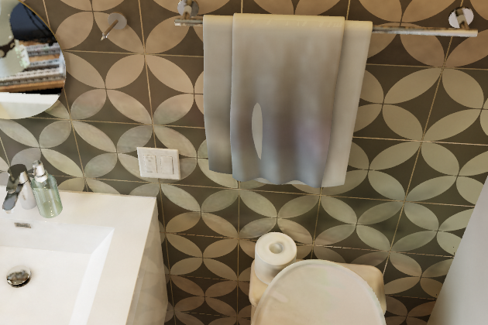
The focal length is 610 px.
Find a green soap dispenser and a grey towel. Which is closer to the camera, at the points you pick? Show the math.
Green soap dispenser: pixel (51, 206), depth ~ 171.6 cm
Grey towel: pixel (277, 130), depth ~ 143.2 cm
Depths: 143.2 < 171.6
Closer to the camera: grey towel
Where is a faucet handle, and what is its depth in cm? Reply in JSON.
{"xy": [22, 176], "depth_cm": 168.6}
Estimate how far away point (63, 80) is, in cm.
152.2
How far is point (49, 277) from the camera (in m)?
1.752
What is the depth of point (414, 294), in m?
1.929
